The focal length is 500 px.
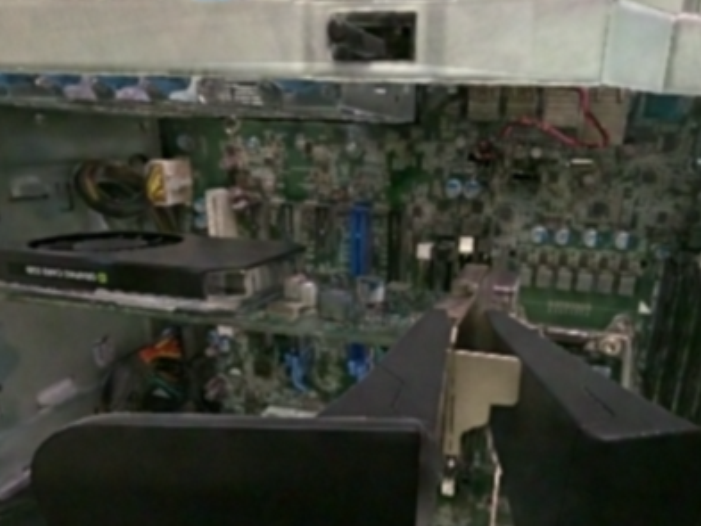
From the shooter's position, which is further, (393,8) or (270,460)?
(393,8)

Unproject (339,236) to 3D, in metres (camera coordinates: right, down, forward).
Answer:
(-0.002, -0.014, 0.289)

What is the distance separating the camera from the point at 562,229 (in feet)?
0.792

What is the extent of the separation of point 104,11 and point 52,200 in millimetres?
145

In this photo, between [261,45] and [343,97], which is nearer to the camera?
[261,45]

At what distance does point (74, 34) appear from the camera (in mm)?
139

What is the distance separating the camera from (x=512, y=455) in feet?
0.261

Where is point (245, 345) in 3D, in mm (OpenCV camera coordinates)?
(-62, 53, 327)

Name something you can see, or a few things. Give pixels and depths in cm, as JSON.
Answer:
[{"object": "gpu", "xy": [150, 268], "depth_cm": 14.9}]

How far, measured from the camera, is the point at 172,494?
0.039 meters

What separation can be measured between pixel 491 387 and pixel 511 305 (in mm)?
66

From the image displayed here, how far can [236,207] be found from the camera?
29.3 cm

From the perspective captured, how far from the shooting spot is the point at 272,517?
0.039 m

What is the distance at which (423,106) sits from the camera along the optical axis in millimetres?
258

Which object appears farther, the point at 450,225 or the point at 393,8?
the point at 450,225

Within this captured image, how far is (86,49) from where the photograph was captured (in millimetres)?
139

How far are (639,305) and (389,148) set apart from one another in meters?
0.154

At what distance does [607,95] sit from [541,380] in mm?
180
